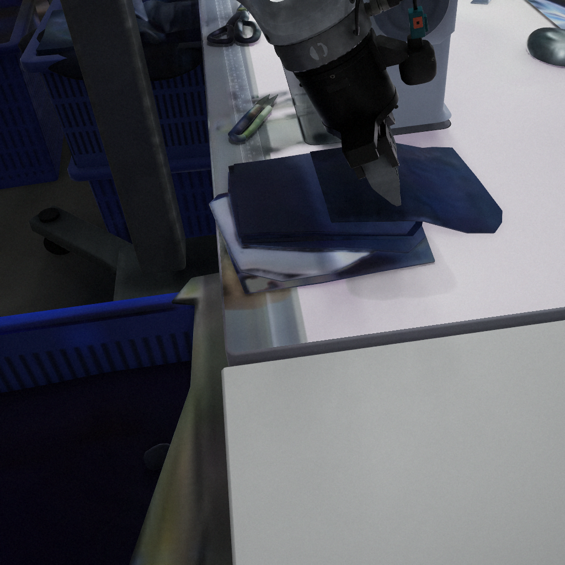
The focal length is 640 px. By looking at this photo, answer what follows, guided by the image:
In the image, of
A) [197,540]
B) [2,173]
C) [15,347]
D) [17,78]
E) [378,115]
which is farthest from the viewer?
[2,173]

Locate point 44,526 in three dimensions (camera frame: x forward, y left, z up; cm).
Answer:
(68.9, 25.7, -26.4)

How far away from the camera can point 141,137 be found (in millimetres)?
1183

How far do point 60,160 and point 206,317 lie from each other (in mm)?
1675

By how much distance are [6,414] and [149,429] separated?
0.191 m

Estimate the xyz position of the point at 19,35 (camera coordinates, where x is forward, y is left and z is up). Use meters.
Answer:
(1.832, 0.754, 0.708)

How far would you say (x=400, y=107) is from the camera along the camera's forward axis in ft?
2.509

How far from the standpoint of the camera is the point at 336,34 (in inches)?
18.49

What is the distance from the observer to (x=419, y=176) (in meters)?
0.684

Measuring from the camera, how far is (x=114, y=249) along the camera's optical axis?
1.611 meters

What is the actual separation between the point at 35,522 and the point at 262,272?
38.0 cm

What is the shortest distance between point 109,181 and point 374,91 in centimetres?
125.1

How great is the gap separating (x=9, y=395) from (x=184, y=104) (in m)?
0.888

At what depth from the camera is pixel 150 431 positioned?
74.4 centimetres

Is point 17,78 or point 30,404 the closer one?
point 30,404

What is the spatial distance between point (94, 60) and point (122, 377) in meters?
0.576

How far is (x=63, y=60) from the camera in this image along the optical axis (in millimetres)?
1374

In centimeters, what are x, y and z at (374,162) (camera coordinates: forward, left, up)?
(54.4, -7.8, 10.2)

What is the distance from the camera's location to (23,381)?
2.676 feet

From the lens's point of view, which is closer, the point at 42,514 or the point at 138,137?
the point at 42,514

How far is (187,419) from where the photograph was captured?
644mm

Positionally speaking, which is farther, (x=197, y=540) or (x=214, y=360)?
(x=214, y=360)

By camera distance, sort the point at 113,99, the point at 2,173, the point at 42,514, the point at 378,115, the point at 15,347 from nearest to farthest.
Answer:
the point at 378,115, the point at 42,514, the point at 15,347, the point at 113,99, the point at 2,173
